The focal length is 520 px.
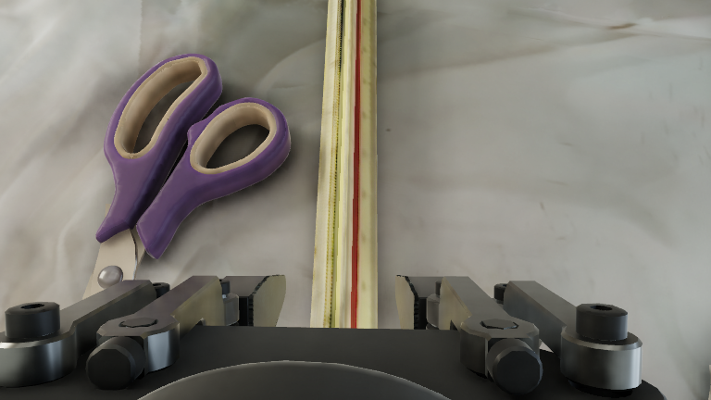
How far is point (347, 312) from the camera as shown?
0.18m

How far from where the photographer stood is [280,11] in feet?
0.90

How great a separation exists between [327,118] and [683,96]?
0.17m

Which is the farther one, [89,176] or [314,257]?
[89,176]

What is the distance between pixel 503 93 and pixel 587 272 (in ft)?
0.31

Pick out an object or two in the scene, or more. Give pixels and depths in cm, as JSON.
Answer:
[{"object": "purple handled scissors", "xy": [130, 218], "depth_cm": 20.6}, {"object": "yellow triangular ruler", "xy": [348, 224], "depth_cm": 19.6}]

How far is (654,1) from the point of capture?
27.8 centimetres

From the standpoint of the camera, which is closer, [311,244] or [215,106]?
[311,244]

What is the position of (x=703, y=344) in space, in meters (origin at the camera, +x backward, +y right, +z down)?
(-0.195, 0.131, 0.055)

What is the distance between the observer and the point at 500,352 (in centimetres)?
6.5

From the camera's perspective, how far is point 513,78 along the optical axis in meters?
0.25

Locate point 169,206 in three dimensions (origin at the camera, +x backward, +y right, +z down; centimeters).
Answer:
(-20.6, -7.4, 0.2)

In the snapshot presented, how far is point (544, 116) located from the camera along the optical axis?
0.24 m

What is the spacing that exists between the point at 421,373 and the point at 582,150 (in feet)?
0.63

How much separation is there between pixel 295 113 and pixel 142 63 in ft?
0.27

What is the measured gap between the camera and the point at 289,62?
0.851 ft

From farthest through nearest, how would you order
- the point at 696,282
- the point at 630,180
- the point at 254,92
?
the point at 254,92 > the point at 630,180 > the point at 696,282

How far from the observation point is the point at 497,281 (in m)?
0.21
